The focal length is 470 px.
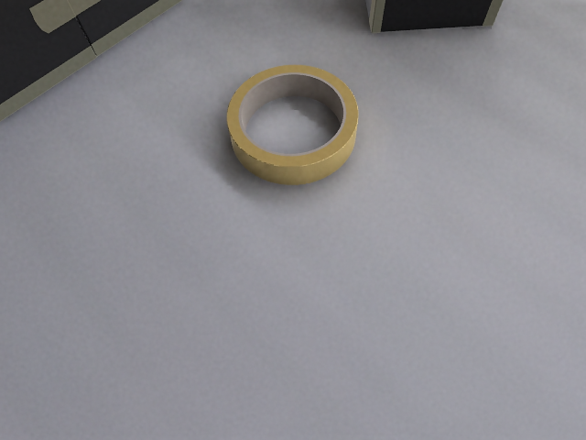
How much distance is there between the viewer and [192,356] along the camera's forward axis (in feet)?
0.952

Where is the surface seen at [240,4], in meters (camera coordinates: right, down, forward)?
(-0.050, -0.205, 0.444)

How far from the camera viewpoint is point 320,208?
0.336 meters

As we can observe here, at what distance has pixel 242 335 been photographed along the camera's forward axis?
29.5 cm

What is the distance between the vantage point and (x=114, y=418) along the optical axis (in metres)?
0.275

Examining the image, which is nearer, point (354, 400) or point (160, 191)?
point (354, 400)

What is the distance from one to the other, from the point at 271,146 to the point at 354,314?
0.479 feet

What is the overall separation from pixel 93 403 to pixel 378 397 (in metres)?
0.169

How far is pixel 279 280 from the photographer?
312 mm

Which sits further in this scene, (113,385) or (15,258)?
(15,258)

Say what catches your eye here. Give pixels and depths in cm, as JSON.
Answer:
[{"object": "yellow tape roll", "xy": [320, 81], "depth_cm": 36.2}]

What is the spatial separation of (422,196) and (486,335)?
104 millimetres

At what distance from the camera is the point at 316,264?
0.316 meters

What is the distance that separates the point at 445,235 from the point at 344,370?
116 mm

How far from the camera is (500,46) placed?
406 millimetres

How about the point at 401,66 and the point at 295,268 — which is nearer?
the point at 295,268

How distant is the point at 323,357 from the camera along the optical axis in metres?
0.287

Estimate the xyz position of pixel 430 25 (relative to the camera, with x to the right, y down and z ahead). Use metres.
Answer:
(0.122, -0.172, 0.413)
